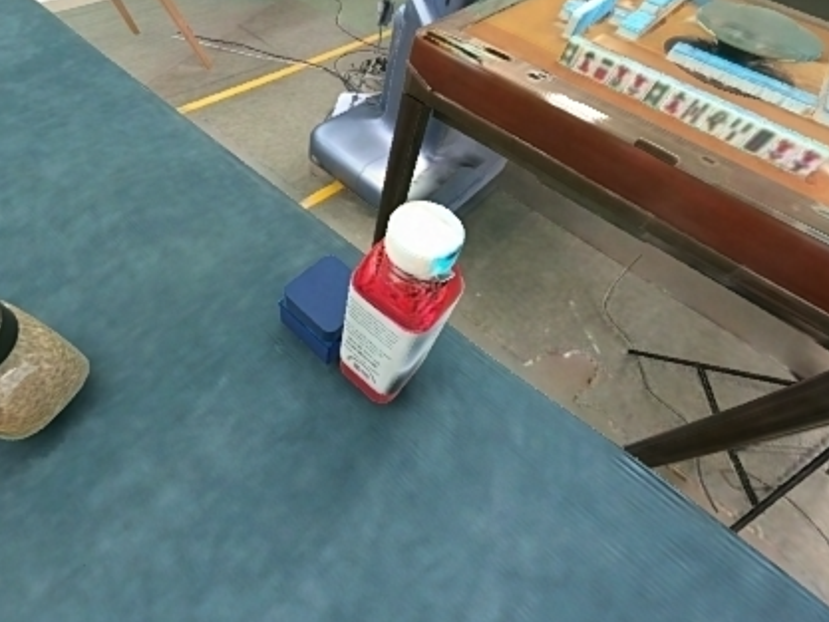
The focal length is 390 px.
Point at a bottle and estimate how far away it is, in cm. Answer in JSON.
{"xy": [396, 324], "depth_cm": 23.1}
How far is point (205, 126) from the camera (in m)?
1.702
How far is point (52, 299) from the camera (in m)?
0.364
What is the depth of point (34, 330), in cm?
26.8
